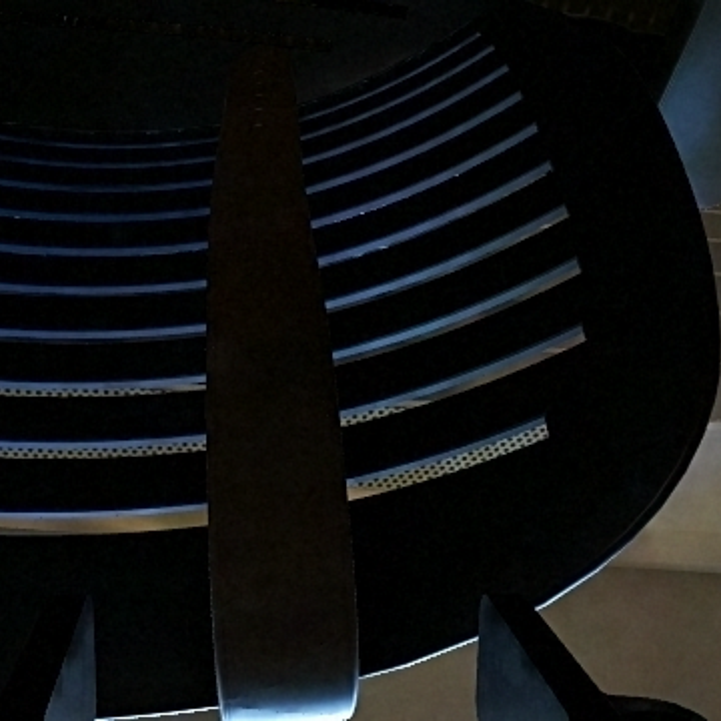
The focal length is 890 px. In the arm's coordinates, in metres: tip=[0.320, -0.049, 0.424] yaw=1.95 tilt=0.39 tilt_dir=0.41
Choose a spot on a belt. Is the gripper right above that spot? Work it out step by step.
Belt: at (269, 245)
Where the gripper would land: (233, 17)
Gap right in the image ≈ 0.007 m
Gap up in the image ≈ -0.015 m
Image right, in the arm's axes = (cos(yaw), sin(yaw)) = (cos(1.95), sin(1.95)) = (-0.370, 0.929)
Image up, in the arm's axes = (-sin(yaw), cos(yaw)) = (-0.929, -0.370)
Move = gap right * image right + gap up * image up = 0.007 * (-0.370, 0.929) + (-0.015) * (-0.929, -0.370) = (0.011, 0.012) m
Target = tip + move = (0.320, -0.049) + (0.011, 0.012) = (0.331, -0.037) m
Distance to move = sqrt(0.011^2 + 0.012^2) = 0.016 m
Lined up (within 0.02 m)? 0.016 < 0.02, so yes
